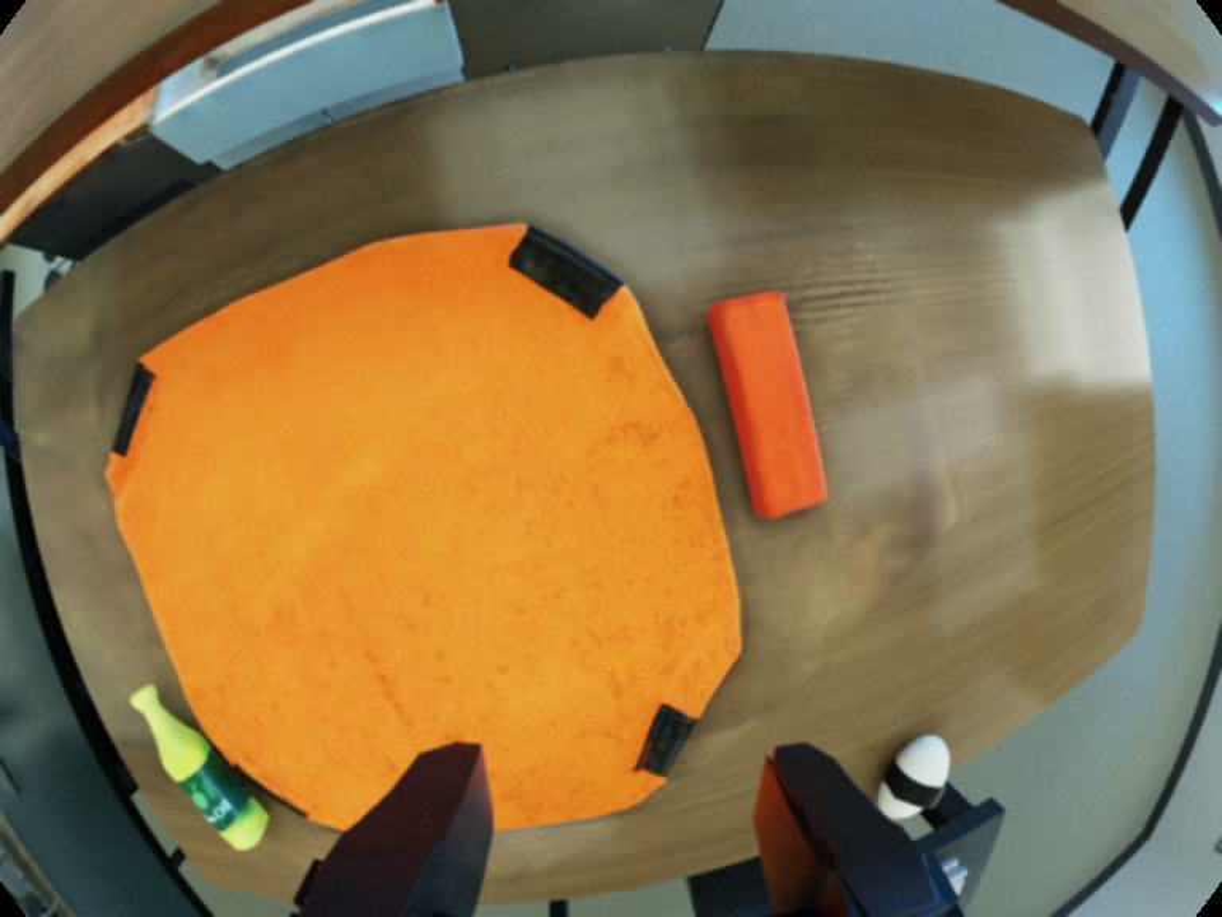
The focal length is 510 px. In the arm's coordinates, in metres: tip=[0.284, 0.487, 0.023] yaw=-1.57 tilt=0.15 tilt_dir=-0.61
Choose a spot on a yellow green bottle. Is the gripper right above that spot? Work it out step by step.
Yellow green bottle: at (202, 771)
Going straight down, the gripper lands at: (590, 585)
Offset right in the image ≈ -0.212 m
Offset up in the image ≈ -0.110 m
Image right, in the arm's axes = (cos(yaw), sin(yaw)) = (cos(-1.57), sin(-1.57)) = (0.001, -1.000)
Image up, in the arm's axes = (-sin(yaw), cos(yaw)) = (1.000, 0.001)
Move = offset right × image right + offset up × image up = -0.212 × (0.001, -1.000) + (-0.110) × (1.000, 0.001) = (-0.110, 0.212) m
New position = tip + move = (0.284, 0.487) + (-0.110, 0.212) = (0.174, 0.699) m
Length of the move = √((-0.110)² + 0.212²) = 0.239 m
Lined up (within 0.02 m)? 0.239 ≥ 0.02, so no
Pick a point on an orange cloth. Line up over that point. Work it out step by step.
Orange cloth: at (500, 570)
Going straight down, the gripper lands at: (590, 585)
Offset right in the image ≈ -0.037 m
Offset up in the image ≈ 0.007 m
Image right, in the arm's axes = (cos(yaw), sin(yaw)) = (cos(-1.57), sin(-1.57)) = (0.001, -1.000)
Image up, in the arm's axes = (-sin(yaw), cos(yaw)) = (1.000, 0.001)
Move = offset right × image right + offset up × image up = -0.037 × (0.001, -1.000) + 0.007 × (1.000, 0.001) = (0.007, 0.037) m
New position = tip + move = (0.284, 0.487) + (0.007, 0.037) = (0.291, 0.524) m
Length of the move = √(0.007² + 0.037²) = 0.038 m
Lined up already (within 0.02 m)? 0.038 ≥ 0.02, so no
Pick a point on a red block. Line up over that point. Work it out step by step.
Red block: at (758, 333)
Going straight down, the gripper lands at: (590, 585)
Offset right in the image ≈ 0.063 m
Offset up in the image ≈ 0.100 m
Image right, in the arm's axes = (cos(yaw), sin(yaw)) = (cos(-1.57), sin(-1.57)) = (0.001, -1.000)
Image up, in the arm's axes = (-sin(yaw), cos(yaw)) = (1.000, 0.001)
Move = offset right × image right + offset up × image up = 0.063 × (0.001, -1.000) + 0.100 × (1.000, 0.001) = (0.100, -0.063) m
New position = tip + move = (0.284, 0.487) + (0.100, -0.063) = (0.384, 0.424) m
Length of the move = √(0.100² + (-0.063)²) = 0.118 m
Lined up already (within 0.02 m)? 0.118 ≥ 0.02, so no
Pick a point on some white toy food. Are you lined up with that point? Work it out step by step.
White toy food: at (902, 785)
Going straight down, the gripper lands at: (590, 585)
Offset right in the image ≈ 0.163 m
Offset up in the image ≈ -0.124 m
Image right, in the arm's axes = (cos(yaw), sin(yaw)) = (cos(-1.57), sin(-1.57)) = (0.001, -1.000)
Image up, in the arm's axes = (-sin(yaw), cos(yaw)) = (1.000, 0.001)
Move = offset right × image right + offset up × image up = 0.163 × (0.001, -1.000) + (-0.124) × (1.000, 0.001) = (-0.124, -0.163) m
New position = tip + move = (0.284, 0.487) + (-0.124, -0.163) = (0.160, 0.324) m
Length of the move = √((-0.124)² + (-0.163)²) = 0.205 m
Lined up (within 0.02 m)? 0.205 ≥ 0.02, so no
